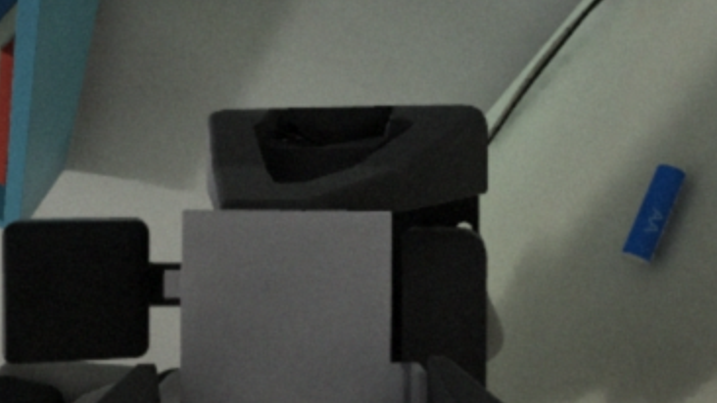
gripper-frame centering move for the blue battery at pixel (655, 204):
184mm right; 96mm down
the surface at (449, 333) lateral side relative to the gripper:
Right
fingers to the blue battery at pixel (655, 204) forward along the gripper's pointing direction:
234mm
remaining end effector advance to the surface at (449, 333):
55mm
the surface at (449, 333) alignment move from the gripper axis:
38mm right; 33mm down
